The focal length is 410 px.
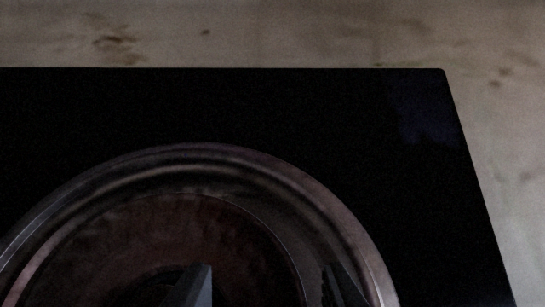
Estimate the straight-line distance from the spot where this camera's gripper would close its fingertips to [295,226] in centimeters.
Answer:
7.0

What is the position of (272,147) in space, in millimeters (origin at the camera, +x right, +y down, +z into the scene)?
(0, -3, 245)

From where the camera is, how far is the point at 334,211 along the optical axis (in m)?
0.21

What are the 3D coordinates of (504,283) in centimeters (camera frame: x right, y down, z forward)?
(11.5, 6.5, 20.2)

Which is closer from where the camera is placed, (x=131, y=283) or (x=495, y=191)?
(x=131, y=283)

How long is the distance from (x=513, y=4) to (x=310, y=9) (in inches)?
6.50

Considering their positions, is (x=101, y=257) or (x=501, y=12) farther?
(x=501, y=12)

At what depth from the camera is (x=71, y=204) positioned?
0.721 ft

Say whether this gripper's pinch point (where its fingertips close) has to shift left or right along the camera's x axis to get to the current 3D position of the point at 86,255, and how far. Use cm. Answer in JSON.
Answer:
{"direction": "left", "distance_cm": 8.2}

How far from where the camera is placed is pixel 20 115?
25.9 cm

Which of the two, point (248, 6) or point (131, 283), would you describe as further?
point (248, 6)

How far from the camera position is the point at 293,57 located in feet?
0.97

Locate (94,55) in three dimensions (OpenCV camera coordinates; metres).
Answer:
(-0.130, -0.071, 0.297)

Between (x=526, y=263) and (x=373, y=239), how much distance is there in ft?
0.27

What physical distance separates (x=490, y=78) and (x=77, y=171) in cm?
27.8

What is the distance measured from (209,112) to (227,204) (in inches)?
3.34

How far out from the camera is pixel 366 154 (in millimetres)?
243

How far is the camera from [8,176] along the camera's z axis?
0.770ft

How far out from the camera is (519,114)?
0.27 m

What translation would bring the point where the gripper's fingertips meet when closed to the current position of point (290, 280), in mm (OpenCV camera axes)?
(10, 4, 26)

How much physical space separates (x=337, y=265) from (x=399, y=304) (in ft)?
0.24

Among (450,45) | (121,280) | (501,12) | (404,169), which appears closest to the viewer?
(121,280)

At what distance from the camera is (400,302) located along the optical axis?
0.647 feet

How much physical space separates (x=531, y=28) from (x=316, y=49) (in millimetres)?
169

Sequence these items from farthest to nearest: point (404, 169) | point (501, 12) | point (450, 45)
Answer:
point (501, 12), point (450, 45), point (404, 169)

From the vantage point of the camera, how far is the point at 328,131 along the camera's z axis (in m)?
0.25
